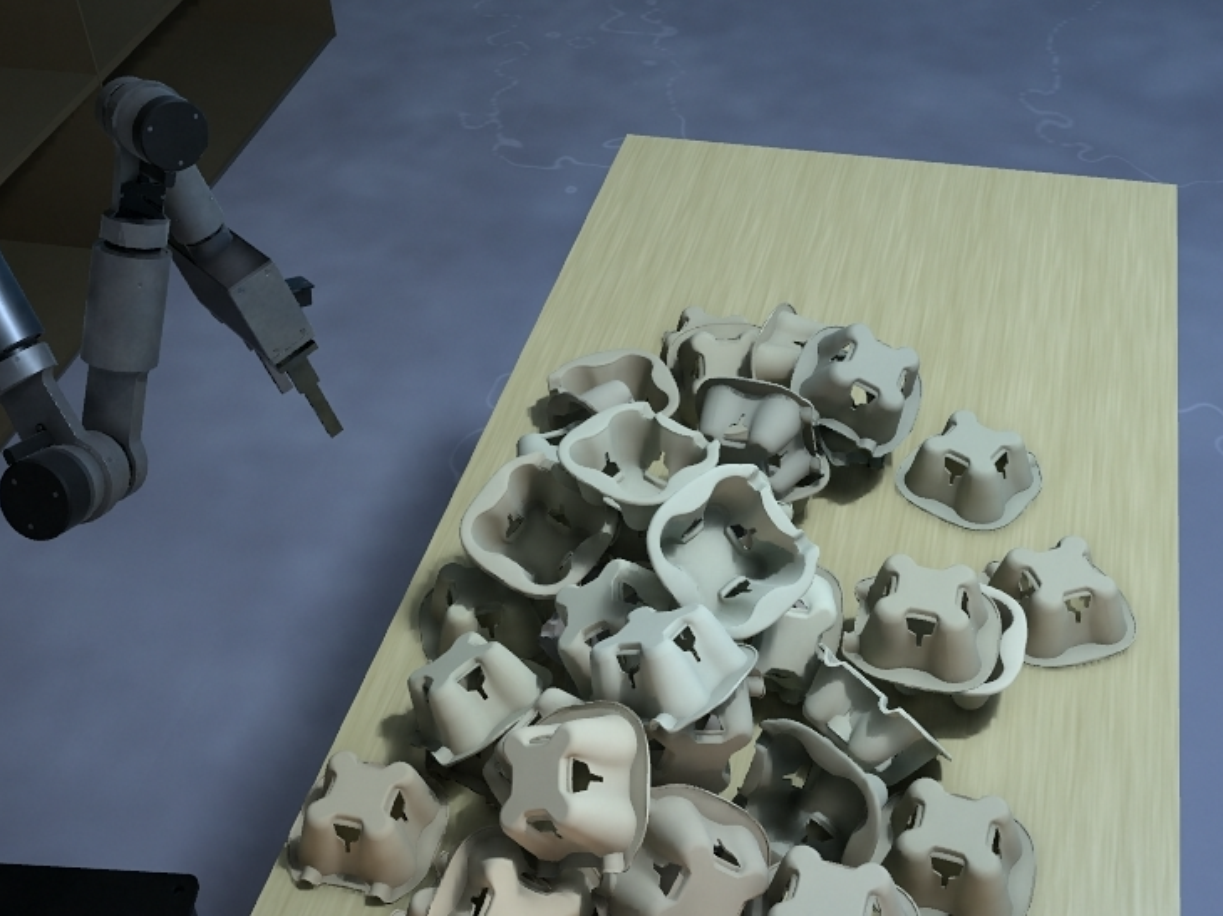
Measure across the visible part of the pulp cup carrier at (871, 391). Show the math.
Actual span ≈ 10.9 cm
Edges: (799, 354), (916, 415)
Span in the image = sqrt((916 - 799)^2 + (415 - 354)^2) = 132 px
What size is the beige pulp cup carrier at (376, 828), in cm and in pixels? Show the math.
Actual span ≈ 10.9 cm
Edges: (300, 809), (440, 844)
Span in the image = sqrt((440 - 300)^2 + (844 - 809)^2) = 144 px
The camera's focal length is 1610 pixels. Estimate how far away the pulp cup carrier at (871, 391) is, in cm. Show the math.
Depth = focal length * actual span / span in the image = 1610 * 10.9 / 132 = 132.9 cm
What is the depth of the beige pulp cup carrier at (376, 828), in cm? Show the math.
Depth = focal length * actual span / span in the image = 1610 * 10.9 / 144 = 121.9 cm
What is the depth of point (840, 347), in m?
1.326
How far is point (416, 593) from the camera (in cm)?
132.3
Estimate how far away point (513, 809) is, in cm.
99.8
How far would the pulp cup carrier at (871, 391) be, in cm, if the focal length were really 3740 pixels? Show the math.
Depth = focal length * actual span / span in the image = 3740 * 10.9 / 132 = 308.8 cm
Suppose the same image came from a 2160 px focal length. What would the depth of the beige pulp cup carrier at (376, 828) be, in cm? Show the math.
Depth = focal length * actual span / span in the image = 2160 * 10.9 / 144 = 163.5 cm
